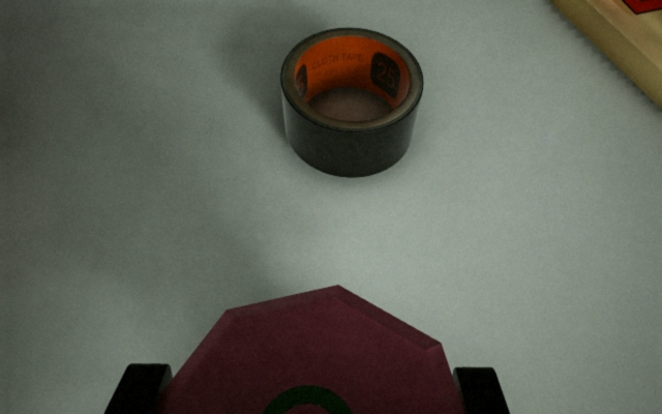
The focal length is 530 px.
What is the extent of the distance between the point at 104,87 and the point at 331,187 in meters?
0.097

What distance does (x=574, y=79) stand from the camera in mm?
209

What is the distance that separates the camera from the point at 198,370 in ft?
0.285

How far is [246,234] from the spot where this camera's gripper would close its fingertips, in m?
0.080

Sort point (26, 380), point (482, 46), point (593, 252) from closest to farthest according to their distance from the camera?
point (26, 380), point (593, 252), point (482, 46)

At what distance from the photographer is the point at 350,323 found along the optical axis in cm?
8.9

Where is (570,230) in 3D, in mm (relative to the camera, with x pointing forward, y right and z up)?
(175, 79, -8)

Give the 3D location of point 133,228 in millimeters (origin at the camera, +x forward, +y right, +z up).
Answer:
(173, -64, -7)

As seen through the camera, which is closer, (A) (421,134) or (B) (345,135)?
(B) (345,135)

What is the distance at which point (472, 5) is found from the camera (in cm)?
23.0

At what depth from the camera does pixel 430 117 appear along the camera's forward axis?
0.198m

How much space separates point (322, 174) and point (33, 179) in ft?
0.324

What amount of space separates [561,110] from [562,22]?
49 mm

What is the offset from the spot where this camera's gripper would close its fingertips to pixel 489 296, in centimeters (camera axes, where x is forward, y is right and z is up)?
(6.2, 5.2, 0.6)

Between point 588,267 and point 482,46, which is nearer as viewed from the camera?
point 588,267

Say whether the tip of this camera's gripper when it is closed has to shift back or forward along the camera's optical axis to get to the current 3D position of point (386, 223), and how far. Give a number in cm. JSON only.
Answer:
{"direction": "forward", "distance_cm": 7.5}

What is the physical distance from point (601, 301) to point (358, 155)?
8.7 cm

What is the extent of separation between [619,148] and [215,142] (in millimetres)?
146

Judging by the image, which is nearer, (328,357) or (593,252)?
(328,357)

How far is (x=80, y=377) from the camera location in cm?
14.9

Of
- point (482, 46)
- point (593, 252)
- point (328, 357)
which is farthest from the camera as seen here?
point (482, 46)

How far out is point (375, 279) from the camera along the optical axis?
16.5 cm

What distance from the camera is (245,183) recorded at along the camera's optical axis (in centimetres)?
18.2

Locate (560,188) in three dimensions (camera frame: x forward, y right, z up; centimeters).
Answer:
(18.3, 7.9, 0.6)

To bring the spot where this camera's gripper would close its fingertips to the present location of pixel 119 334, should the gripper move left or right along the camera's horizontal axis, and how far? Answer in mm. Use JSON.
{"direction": "left", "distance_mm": 58}

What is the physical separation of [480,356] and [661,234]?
0.252 feet

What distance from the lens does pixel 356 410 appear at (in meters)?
0.082
